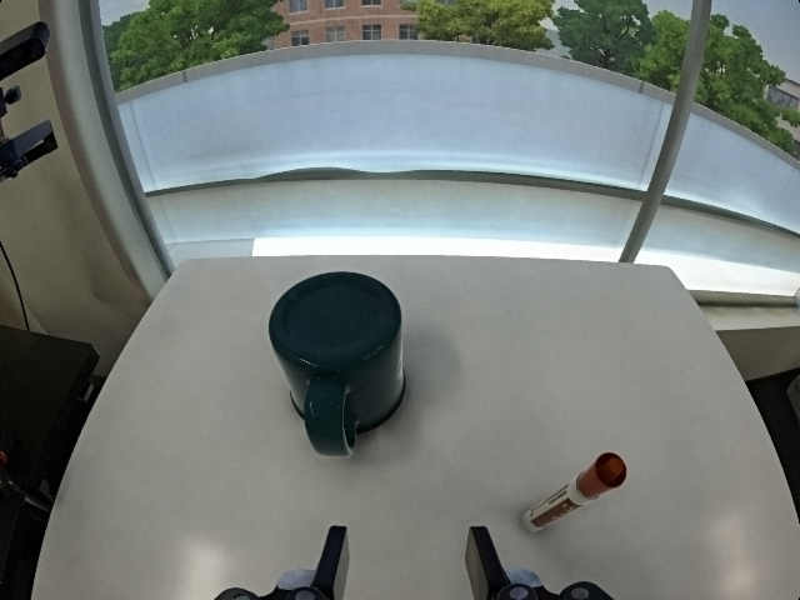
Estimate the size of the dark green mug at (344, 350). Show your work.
Physical size ≈ 13.0 cm
Opposite edges: (317, 275), (373, 429)
Size in pixels = sqrt((373 - 317)^2 + (429 - 275)^2) = 164 px
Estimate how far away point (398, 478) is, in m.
0.236
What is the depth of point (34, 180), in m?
0.449
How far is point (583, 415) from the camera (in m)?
0.269
